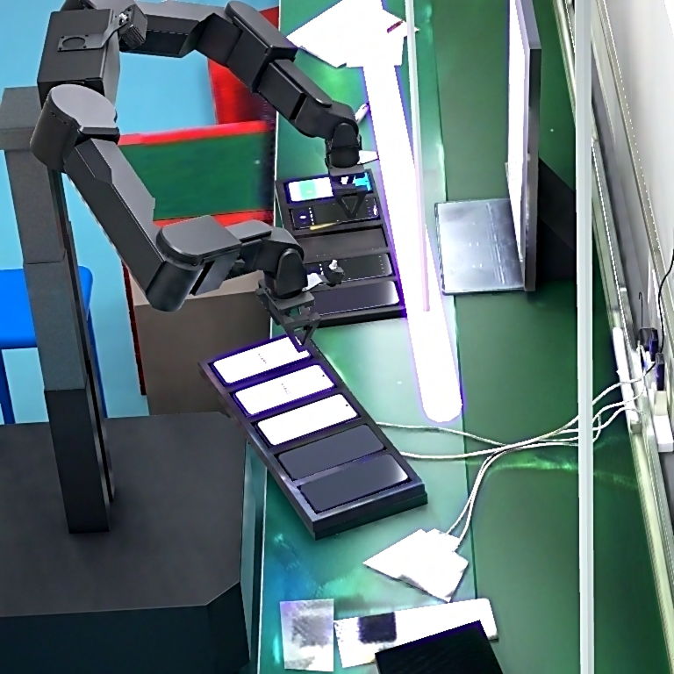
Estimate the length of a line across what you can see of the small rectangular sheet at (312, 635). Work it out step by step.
Real span ~ 7.7 cm
Edge pixels: (282, 635), (333, 635)
Span in pixels = 333 - 282 = 51 px
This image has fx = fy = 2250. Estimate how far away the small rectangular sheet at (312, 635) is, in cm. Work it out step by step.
Depth = focal length * real span / span in pixels = 2250 * 7.7 / 51 = 339.7 cm
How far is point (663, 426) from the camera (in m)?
3.742
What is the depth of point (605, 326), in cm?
403.2
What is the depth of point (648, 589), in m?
3.456
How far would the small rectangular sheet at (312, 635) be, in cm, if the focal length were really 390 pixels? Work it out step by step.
Depth = focal length * real span / span in pixels = 390 * 7.7 / 51 = 58.9 cm
